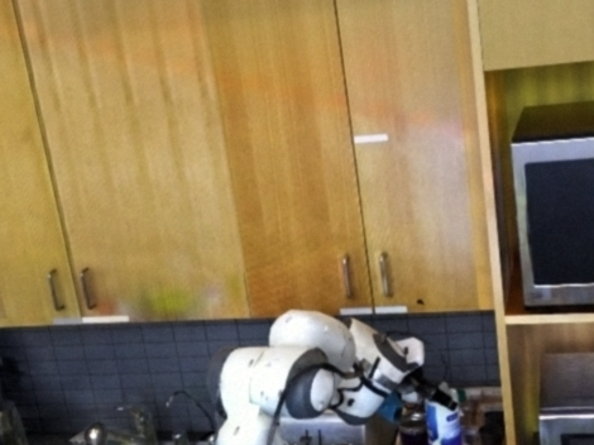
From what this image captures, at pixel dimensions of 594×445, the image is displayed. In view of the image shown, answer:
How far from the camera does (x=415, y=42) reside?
182.5cm

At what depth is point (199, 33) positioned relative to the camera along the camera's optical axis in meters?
1.966

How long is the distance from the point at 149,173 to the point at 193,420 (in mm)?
874

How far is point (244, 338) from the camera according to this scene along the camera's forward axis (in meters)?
2.491

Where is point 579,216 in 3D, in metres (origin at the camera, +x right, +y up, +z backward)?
(0.548, 0.011, -1.631)

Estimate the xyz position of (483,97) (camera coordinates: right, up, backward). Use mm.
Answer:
(358, 239, -1631)

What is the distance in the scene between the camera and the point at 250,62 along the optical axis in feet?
6.381

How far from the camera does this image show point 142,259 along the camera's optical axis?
2.166 m

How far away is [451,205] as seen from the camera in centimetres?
189.5

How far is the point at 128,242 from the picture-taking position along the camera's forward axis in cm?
216.4

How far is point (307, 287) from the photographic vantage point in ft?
6.728

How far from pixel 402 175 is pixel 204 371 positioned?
3.214 feet

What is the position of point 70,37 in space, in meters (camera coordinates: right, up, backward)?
(-0.514, 0.425, -2.063)

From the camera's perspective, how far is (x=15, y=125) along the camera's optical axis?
2.169 m

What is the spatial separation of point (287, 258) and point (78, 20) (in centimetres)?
72.0

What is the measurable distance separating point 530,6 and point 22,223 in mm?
1356
